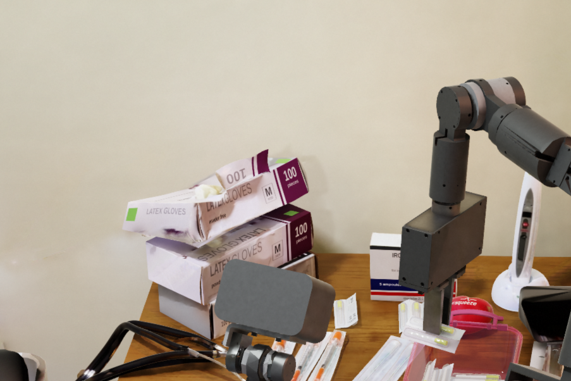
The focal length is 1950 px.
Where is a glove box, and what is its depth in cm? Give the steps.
Location: (219, 197)
Endpoints: (141, 233), (304, 170)
Span in the image = √((304 − 141)² + (233 − 170)²) = 175 px
Physical span ≈ 26.3 cm
Distance from the camera = focal length × physical span / span in the image = 1950 × 26.3 / 175 = 293.1 cm
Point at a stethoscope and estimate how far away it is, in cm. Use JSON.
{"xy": [184, 352], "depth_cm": 271.5}
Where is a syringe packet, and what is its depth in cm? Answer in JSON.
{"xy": [324, 364], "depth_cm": 271.4}
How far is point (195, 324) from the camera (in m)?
2.817
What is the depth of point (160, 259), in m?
2.799
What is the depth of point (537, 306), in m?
2.724
